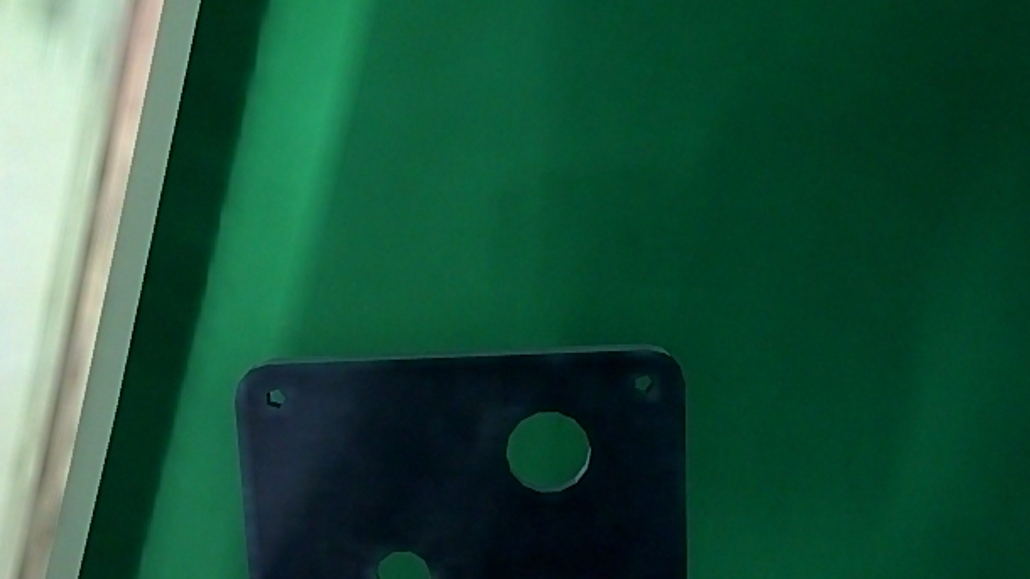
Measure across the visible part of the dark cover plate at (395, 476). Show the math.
True size ≈ 4.5 cm
Opposite edges: (245, 528), (686, 522)
Apparent size = √((686 − 245)² + (528 − 522)²) = 441 px
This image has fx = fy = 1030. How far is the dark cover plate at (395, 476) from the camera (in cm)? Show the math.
Distance from the camera = focal length × true size ÷ apparent size = 1030 × 4.5 ÷ 441 = 10.5 cm
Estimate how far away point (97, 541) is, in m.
0.151
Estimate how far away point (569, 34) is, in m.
0.142
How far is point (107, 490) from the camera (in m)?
0.150
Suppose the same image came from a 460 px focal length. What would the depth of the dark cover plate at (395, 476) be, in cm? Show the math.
Distance from the camera = focal length × true size ÷ apparent size = 460 × 4.5 ÷ 441 = 4.7 cm
